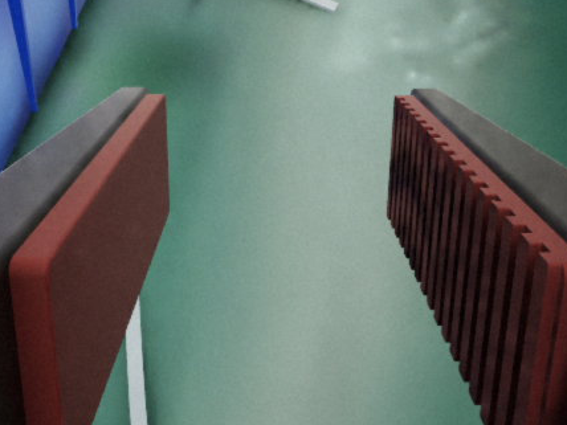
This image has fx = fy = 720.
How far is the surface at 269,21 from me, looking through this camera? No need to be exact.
12 in.
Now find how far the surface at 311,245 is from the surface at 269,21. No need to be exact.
4 in.
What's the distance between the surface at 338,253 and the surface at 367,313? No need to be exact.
1 in.
